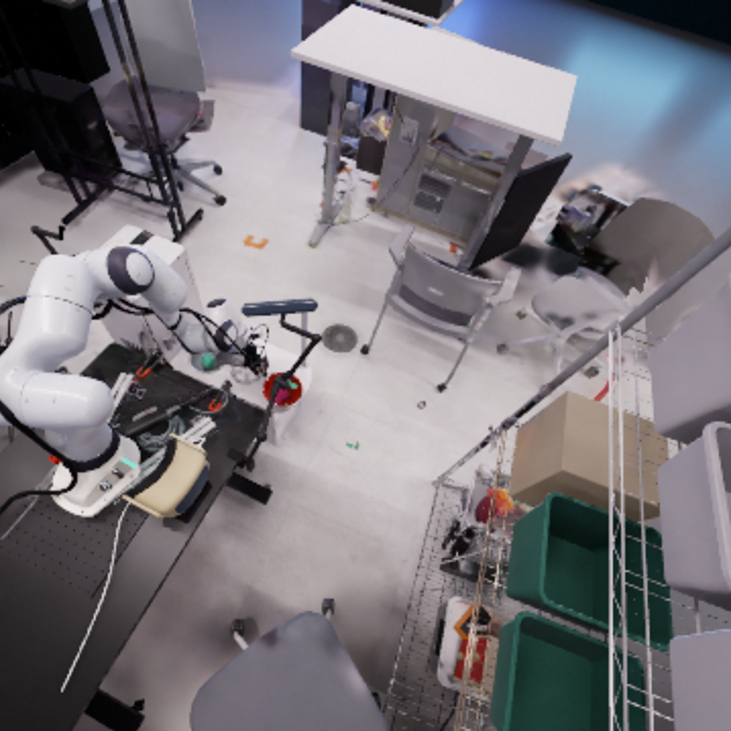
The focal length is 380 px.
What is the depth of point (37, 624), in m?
0.884
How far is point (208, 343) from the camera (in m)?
1.199
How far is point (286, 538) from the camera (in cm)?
174.1
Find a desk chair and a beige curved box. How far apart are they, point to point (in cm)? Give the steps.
Desk chair: at (259, 721), depth ≈ 106.3 cm
Beige curved box: at (178, 459), depth ≈ 96.0 cm
Difference in the image plane ≈ 77.4 cm
Depth difference = 106.3 − 96.0 = 10.3 cm
Distance = √(difference in the image plane² + depth difference²) = √(77.4² + 10.3²) = 78.1 cm
